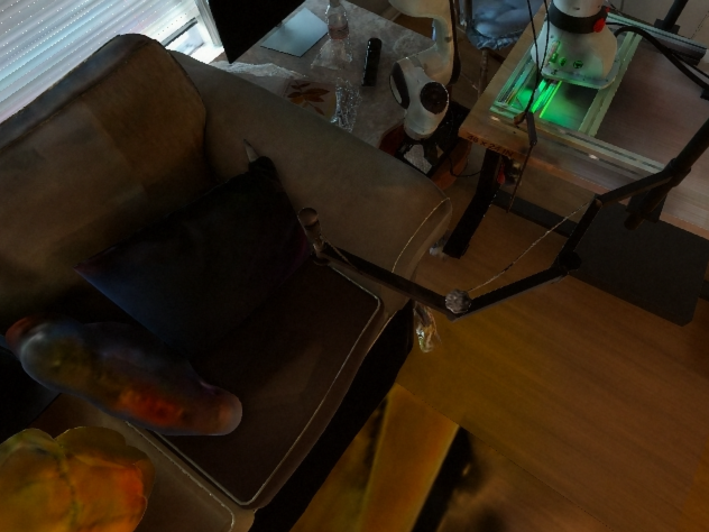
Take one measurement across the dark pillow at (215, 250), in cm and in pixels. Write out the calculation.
True size ≈ 42.3 cm
Edges: (130, 314), (288, 197)
Apparent size = √((288 - 130)² + (314 - 197)²) = 197 px
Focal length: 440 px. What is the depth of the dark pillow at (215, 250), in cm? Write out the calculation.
Depth = focal length × true size / apparent size = 440 × 42.3 / 197 = 94.5 cm
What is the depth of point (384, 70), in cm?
142.0
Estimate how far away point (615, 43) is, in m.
1.073
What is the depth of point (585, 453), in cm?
143.5
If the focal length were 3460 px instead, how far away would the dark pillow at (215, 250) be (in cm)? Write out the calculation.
Depth = focal length × true size / apparent size = 3460 × 42.3 / 197 = 742.9 cm
